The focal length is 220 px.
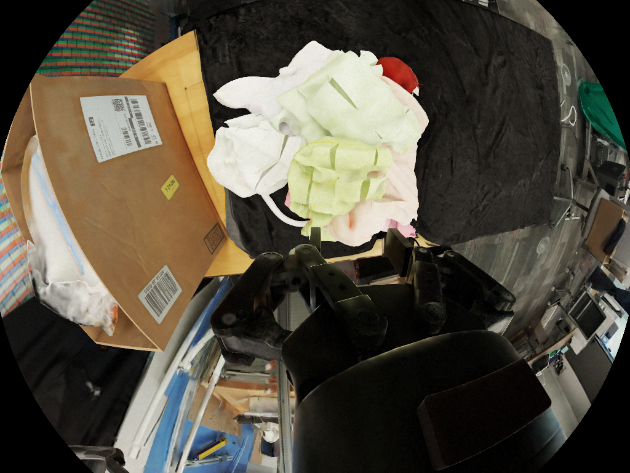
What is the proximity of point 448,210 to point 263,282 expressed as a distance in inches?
19.27

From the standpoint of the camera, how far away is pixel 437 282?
8.7cm

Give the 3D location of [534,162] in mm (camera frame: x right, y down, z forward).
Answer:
(599, -202, 373)

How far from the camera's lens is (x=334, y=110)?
23.7 centimetres

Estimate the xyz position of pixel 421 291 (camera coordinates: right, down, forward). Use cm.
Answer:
(4.2, 2.2, 8.0)

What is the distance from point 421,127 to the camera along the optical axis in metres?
0.330

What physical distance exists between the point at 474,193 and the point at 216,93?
0.584 metres

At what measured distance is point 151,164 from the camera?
282mm

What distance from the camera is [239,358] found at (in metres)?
0.079

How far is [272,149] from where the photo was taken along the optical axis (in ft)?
1.029

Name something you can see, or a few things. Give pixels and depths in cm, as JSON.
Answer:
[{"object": "long white tube", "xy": [202, 406], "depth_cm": 65.8}, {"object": "yellow-green cloth", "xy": [319, 168], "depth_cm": 22.7}, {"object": "pale green cloth", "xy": [323, 105], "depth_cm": 23.8}, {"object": "white cloth", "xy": [257, 149], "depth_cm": 31.4}, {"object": "cardboard box", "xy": [163, 215], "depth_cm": 29.9}]

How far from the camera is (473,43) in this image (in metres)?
0.260

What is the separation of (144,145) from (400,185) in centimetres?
42.8

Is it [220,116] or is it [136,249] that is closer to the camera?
[136,249]

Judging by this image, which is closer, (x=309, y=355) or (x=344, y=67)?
(x=309, y=355)

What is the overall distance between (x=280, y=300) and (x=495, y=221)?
1.992 feet

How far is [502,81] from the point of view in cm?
29.0

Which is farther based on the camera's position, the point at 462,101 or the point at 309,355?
the point at 462,101
